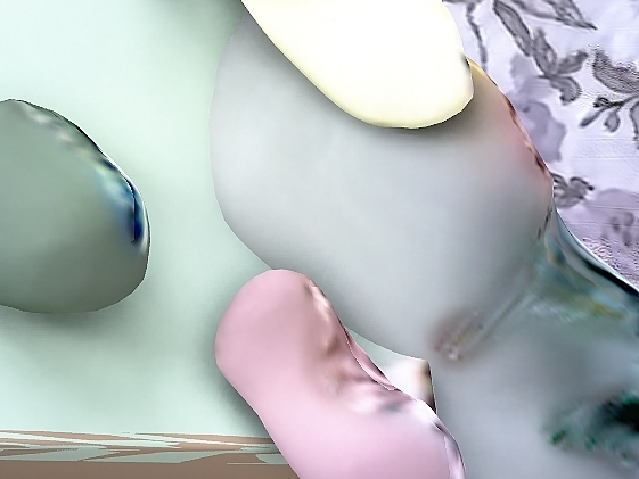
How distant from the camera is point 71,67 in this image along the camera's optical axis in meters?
0.858

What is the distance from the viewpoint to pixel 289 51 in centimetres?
86.6

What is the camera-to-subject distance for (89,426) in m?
0.804

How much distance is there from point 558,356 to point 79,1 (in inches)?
7.33

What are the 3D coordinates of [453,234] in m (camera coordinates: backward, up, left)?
(-0.865, 0.001, -0.042)

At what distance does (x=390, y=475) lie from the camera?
0.801 meters

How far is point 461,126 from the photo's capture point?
0.865 metres

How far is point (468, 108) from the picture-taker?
867 millimetres

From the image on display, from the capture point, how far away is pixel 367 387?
0.818 metres

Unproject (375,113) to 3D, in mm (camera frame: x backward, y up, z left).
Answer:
(-854, 39, -17)

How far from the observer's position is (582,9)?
1.525 m

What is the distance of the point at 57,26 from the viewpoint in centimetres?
86.3

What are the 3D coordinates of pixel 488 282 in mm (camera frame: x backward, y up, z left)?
(-867, -13, -52)

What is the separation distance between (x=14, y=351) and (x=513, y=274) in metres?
0.163
